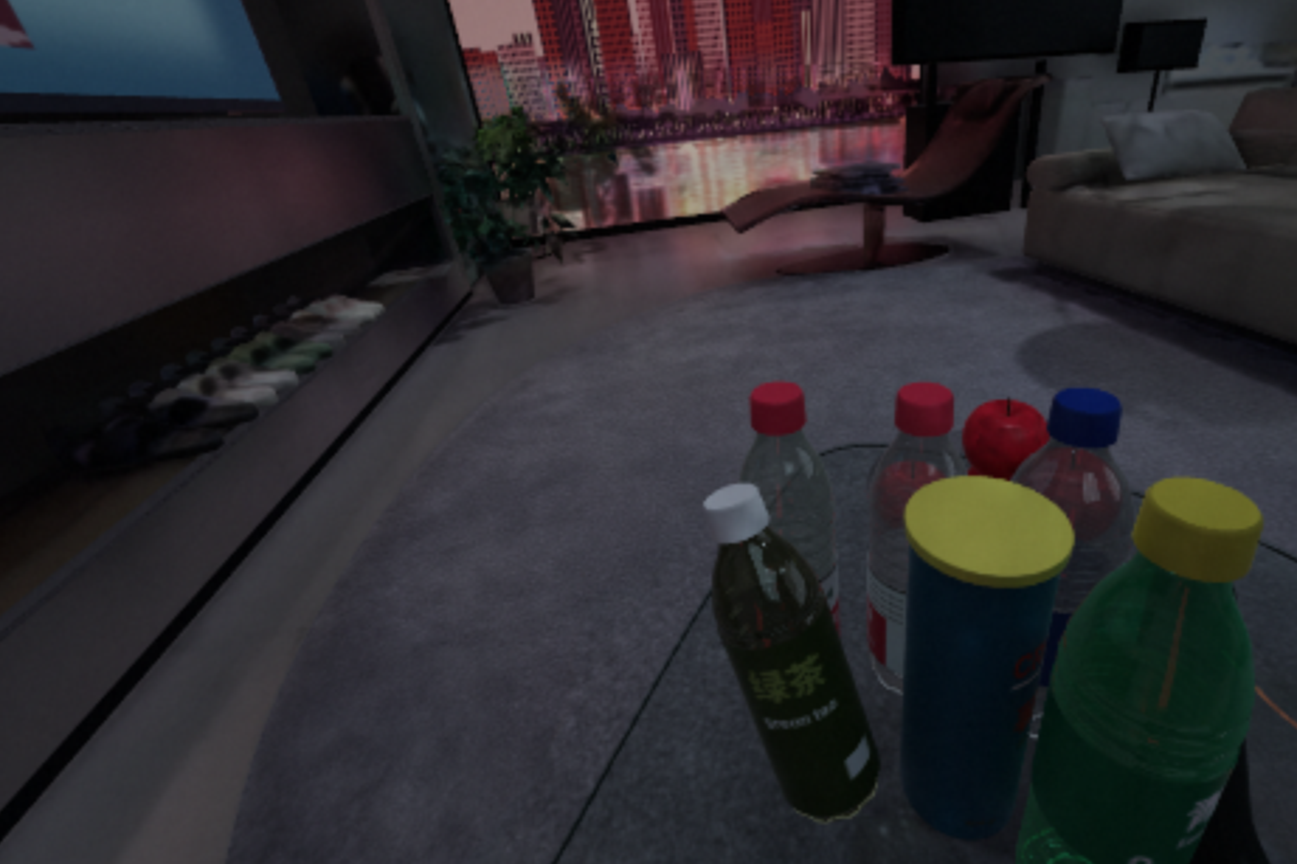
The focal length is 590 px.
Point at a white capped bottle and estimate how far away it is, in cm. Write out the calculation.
Location: (806, 750)
Edges: (742, 695), (846, 659)
Apparent size = sqrt((846 - 742)^2 + (695 - 659)^2) = 110 px
True size: about 6.0 cm
Distance from the camera = focal length * true size / apparent size = 590 * 6.0 / 110 = 32.2 cm
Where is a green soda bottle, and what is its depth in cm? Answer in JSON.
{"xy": [1138, 713], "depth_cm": 20.5}
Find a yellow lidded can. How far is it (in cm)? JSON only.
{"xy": [988, 637], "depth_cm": 25.8}
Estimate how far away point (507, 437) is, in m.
1.620
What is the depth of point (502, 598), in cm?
107.4
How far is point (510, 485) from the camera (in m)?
1.405
